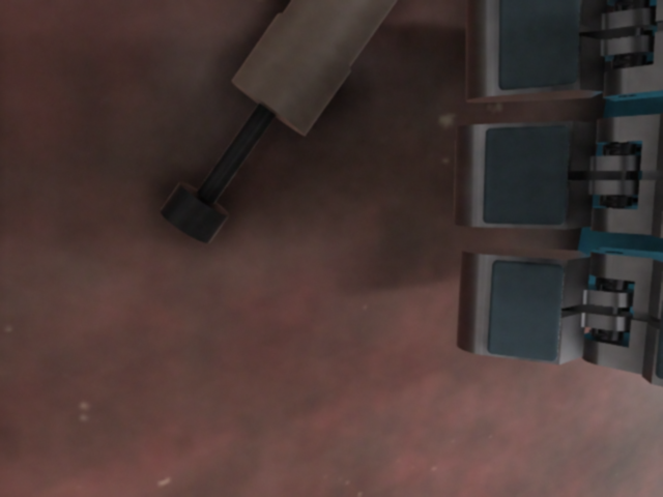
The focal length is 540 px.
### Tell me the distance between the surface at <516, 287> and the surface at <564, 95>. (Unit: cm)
Roughly 4.7 centimeters.

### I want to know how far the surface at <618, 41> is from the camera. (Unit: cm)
Roughly 11.8 centimeters.

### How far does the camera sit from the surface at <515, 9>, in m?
Roughly 0.115 meters.

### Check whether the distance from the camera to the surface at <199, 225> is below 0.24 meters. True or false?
True.

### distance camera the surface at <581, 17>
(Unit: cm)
Roughly 11.3 centimeters.

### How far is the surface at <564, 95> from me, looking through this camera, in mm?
Roughly 127 millimeters.

